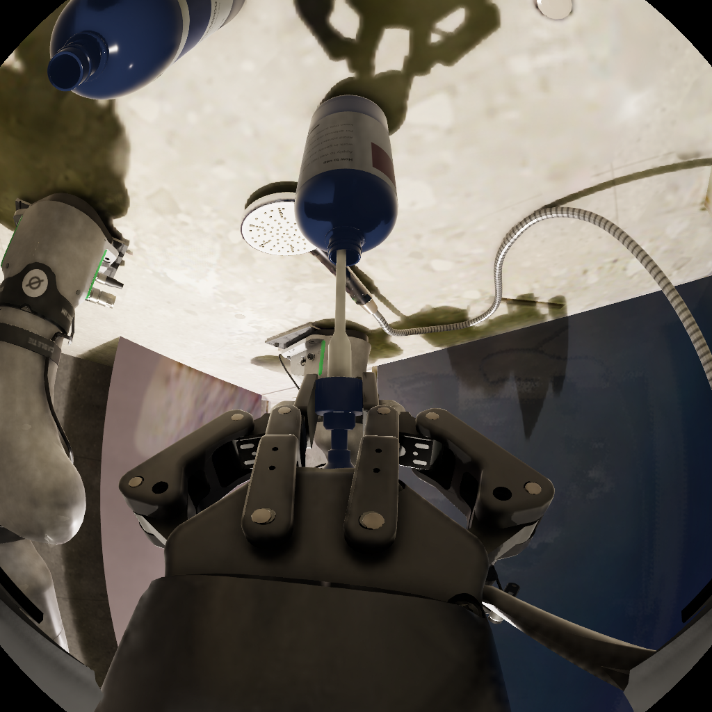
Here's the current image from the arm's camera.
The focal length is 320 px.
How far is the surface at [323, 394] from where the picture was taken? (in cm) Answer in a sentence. In camera coordinates, the surface at [323, 394] has a depth of 14.7 cm.
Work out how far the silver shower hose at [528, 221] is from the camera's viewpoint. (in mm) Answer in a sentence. Relative to the camera, the silver shower hose at [528, 221] sits at a depth of 337 mm.
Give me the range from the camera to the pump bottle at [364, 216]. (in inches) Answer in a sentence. Along the camera's viewing axis, the pump bottle at [364, 216] is 7.0 in out.
